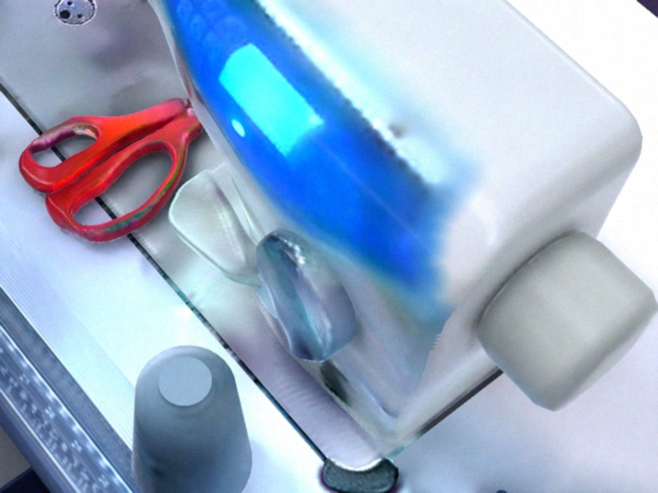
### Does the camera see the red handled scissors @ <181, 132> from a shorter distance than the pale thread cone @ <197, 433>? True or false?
false

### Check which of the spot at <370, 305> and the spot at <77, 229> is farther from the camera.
spot at <77, 229>

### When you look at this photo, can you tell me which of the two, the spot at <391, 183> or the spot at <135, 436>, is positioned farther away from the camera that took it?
spot at <135, 436>

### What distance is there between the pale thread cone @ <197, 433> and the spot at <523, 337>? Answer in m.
0.157

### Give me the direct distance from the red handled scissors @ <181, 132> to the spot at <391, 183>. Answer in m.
0.270

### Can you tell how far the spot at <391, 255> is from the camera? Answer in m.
0.509

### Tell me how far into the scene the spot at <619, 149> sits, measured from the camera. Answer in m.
0.513

